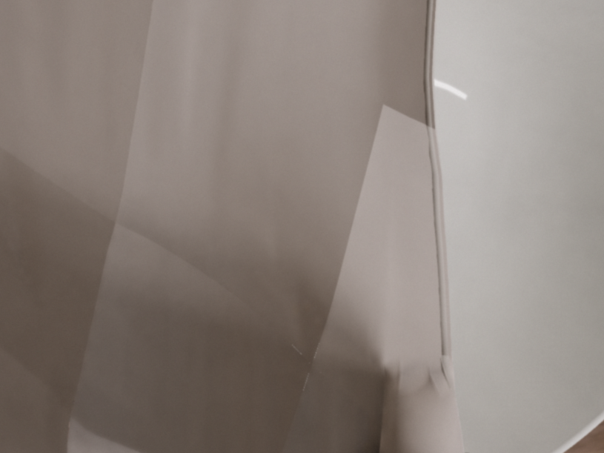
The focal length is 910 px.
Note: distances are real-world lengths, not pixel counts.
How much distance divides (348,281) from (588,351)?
0.13 m

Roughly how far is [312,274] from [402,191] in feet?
0.05

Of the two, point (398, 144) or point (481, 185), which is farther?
point (481, 185)

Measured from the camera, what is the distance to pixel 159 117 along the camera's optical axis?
0.394ft

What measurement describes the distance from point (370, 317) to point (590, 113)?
119 millimetres

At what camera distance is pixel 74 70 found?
126 mm

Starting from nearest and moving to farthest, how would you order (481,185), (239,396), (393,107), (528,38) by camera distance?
(393,107) → (239,396) → (528,38) → (481,185)

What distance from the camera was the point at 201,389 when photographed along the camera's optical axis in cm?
13.1

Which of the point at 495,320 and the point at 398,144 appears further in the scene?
the point at 495,320

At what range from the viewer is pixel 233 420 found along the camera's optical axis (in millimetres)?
129

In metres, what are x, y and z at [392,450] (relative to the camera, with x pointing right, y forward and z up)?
(0.010, 0.100, -0.025)

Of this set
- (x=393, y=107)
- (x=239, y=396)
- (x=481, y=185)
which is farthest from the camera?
(x=481, y=185)

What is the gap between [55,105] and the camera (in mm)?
131

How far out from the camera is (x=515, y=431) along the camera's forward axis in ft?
0.73

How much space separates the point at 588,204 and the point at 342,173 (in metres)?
0.13

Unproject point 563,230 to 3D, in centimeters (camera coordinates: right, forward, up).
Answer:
(6.5, 22.2, -0.1)

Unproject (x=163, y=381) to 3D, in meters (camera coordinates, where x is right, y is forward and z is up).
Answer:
(-0.020, 0.134, -0.022)

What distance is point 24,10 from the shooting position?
0.421 feet

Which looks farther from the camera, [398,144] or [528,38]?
[528,38]

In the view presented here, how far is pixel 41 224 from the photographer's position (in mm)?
139

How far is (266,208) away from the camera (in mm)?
114

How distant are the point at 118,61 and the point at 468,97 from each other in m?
0.11
